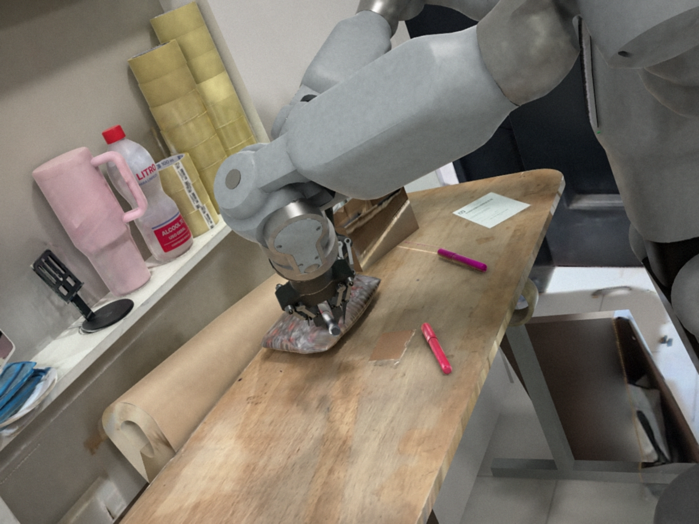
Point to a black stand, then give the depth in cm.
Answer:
[118, 310], 115.3 cm

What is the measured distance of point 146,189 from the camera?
1233mm

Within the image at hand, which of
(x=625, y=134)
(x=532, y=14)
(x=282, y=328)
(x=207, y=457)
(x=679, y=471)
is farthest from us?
(x=679, y=471)

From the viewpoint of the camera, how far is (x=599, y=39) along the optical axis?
500mm

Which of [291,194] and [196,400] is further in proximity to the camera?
[196,400]

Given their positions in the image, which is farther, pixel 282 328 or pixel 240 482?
pixel 282 328

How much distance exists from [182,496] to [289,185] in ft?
1.889

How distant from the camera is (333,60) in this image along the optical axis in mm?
1131

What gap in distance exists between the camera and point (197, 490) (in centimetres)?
102.4

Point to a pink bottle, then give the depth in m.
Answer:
(111, 243), 1.172 m

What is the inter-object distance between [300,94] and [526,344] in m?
0.985

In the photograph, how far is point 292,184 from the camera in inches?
25.36

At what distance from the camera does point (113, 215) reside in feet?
3.832

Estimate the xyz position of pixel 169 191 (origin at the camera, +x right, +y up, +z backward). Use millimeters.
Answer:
(-323, 126, -1313)

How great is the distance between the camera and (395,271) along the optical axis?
140.6 cm

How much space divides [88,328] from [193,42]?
1.918 ft

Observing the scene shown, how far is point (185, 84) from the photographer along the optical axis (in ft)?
4.404

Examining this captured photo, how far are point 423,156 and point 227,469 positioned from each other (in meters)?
0.631

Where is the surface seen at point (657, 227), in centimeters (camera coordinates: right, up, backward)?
(43.6, 4.8, -103.5)

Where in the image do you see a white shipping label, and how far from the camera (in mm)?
[481,212], 1494 mm
